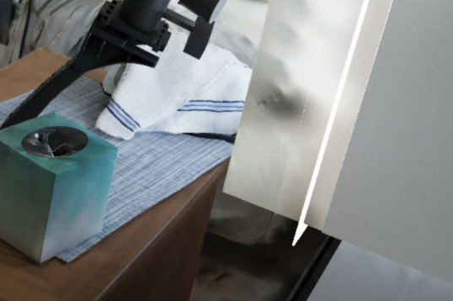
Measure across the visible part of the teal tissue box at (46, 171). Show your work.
True size ≈ 18.6 cm
Edges: (29, 257), (59, 113)
Size in pixels = sqrt((59 - 29)^2 + (257 - 113)^2) = 147 px
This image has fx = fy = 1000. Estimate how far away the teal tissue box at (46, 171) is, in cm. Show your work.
Distance = focal length * true size / size in pixels = 1000 * 18.6 / 147 = 126.5 cm
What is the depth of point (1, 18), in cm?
214.4
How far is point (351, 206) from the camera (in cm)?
119.4
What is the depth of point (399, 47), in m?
1.106
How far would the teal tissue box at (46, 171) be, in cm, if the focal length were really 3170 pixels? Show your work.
Distance = focal length * true size / size in pixels = 3170 * 18.6 / 147 = 401.1 cm
